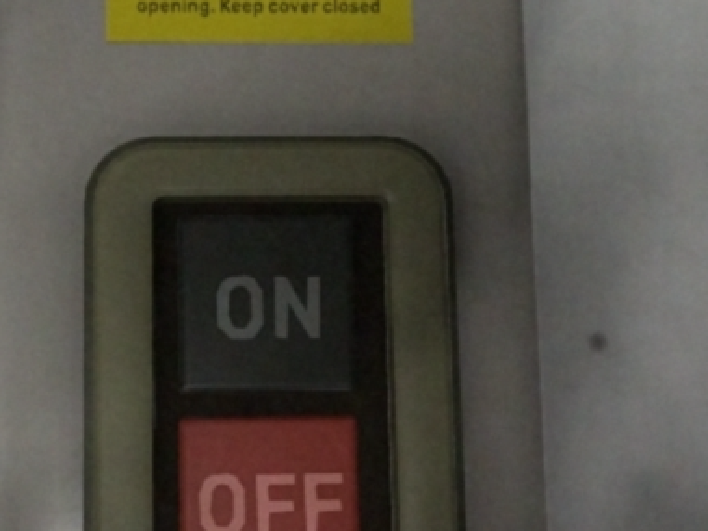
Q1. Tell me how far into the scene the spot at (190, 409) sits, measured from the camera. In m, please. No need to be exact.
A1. 0.12

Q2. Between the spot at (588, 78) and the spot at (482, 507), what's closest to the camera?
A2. spot at (482, 507)

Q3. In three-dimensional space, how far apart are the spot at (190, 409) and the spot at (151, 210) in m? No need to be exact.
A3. 0.02

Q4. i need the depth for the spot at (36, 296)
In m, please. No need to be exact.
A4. 0.12

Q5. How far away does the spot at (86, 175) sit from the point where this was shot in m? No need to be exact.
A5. 0.12

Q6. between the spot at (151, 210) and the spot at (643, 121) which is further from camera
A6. spot at (643, 121)

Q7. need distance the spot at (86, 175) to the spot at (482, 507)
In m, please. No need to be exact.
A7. 0.05

